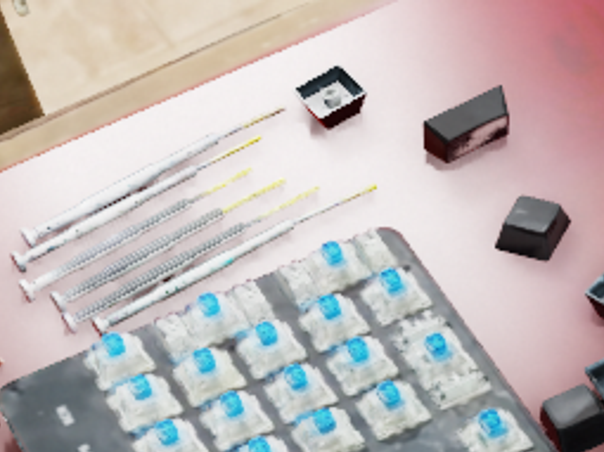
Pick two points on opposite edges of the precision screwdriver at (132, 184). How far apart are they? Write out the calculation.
True size ~ 9.1 cm
Edge pixels: (24, 239), (286, 108)
Size in the image = sqrt((286 - 24)**2 + (239 - 108)**2) = 293 px
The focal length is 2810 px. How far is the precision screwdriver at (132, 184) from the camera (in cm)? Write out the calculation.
Depth = focal length * true size / size in the image = 2810 * 9.1 / 293 = 87.3 cm
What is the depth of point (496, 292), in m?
0.828
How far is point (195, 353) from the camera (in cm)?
78.6
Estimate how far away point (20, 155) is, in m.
0.884
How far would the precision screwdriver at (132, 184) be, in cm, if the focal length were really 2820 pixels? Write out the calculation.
Depth = focal length * true size / size in the image = 2820 * 9.1 / 293 = 87.6 cm
